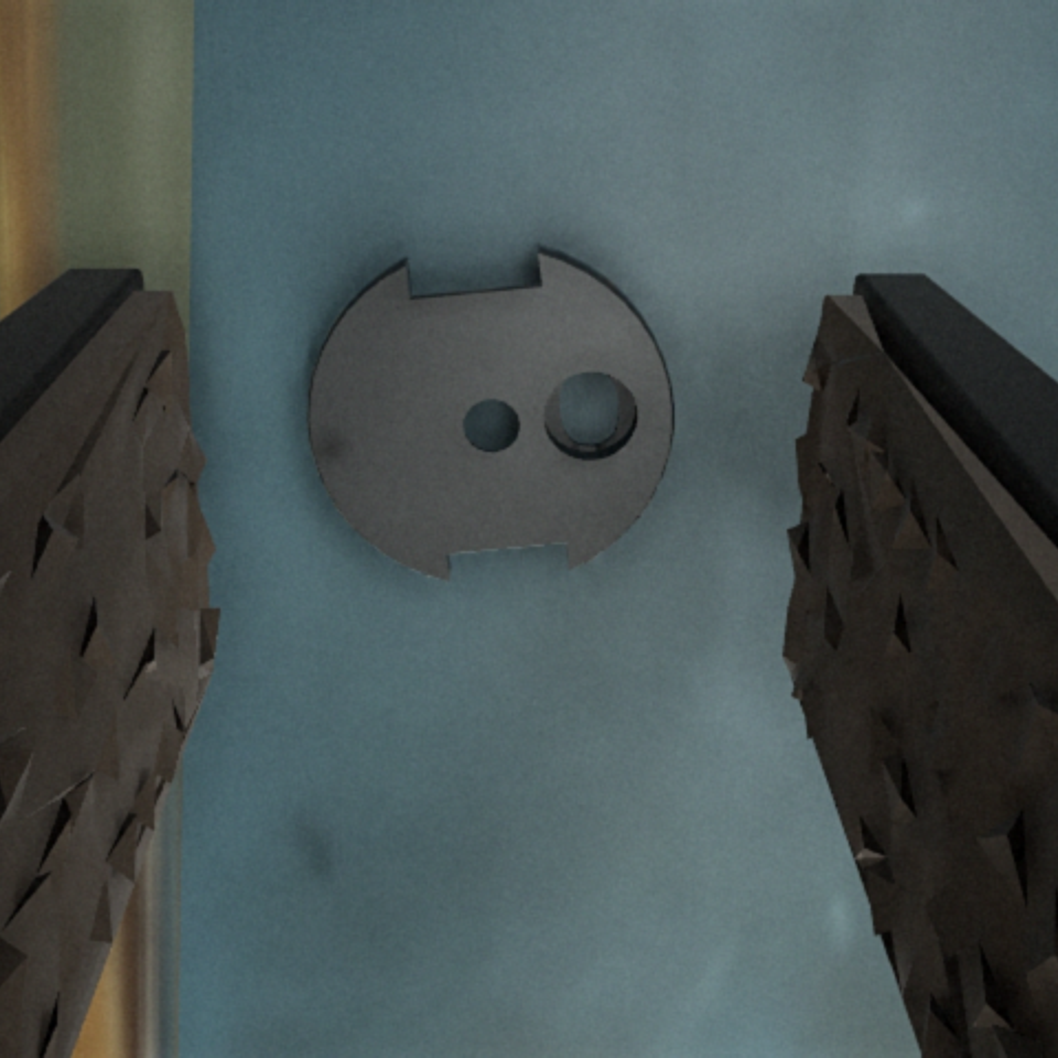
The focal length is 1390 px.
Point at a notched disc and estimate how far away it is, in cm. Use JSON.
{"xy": [375, 397], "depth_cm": 9.1}
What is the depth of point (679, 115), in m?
0.087
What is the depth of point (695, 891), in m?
0.113
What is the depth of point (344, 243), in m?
0.090
